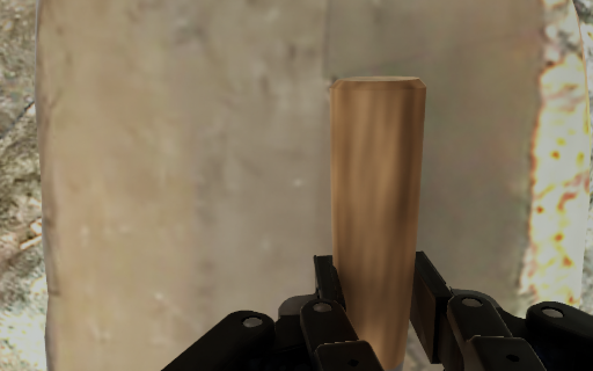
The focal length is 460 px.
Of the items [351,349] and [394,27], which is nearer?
[351,349]

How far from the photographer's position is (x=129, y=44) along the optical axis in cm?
18.4

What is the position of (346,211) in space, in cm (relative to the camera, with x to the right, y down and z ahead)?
(1.5, 0.8, 13.9)

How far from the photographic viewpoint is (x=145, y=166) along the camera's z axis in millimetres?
192

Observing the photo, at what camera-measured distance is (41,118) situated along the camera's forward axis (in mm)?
193

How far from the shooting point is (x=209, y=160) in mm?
192

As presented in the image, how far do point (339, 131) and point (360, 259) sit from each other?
39mm

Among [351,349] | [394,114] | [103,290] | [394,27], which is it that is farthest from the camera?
[103,290]

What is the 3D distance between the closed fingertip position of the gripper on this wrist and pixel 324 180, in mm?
46

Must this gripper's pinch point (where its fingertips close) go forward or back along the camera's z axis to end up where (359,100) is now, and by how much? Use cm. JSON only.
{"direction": "back", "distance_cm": 4.1}

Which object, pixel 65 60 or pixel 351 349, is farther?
pixel 65 60

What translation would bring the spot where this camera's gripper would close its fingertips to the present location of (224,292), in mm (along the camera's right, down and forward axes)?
(-58, 13, 35)

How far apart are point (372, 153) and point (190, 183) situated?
93 mm

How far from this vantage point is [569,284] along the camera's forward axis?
8.74 inches

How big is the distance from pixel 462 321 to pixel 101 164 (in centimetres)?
15.3

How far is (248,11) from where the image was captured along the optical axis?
7.09 inches

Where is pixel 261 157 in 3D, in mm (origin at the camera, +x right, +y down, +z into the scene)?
(-15, -12, 191)

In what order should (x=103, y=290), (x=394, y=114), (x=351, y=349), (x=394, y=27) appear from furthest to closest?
(x=103, y=290) → (x=394, y=27) → (x=394, y=114) → (x=351, y=349)

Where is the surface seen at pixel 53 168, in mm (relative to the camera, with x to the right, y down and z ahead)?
(-103, -7, 194)

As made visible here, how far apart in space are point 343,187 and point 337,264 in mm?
28

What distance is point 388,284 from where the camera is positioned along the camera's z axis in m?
0.142

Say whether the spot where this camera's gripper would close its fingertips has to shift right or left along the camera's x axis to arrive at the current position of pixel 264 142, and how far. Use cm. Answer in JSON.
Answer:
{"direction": "left", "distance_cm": 3.9}

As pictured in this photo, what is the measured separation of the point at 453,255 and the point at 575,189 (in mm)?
64

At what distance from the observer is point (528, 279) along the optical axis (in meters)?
0.212

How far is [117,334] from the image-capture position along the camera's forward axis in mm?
207

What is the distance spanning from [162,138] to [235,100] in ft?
0.113
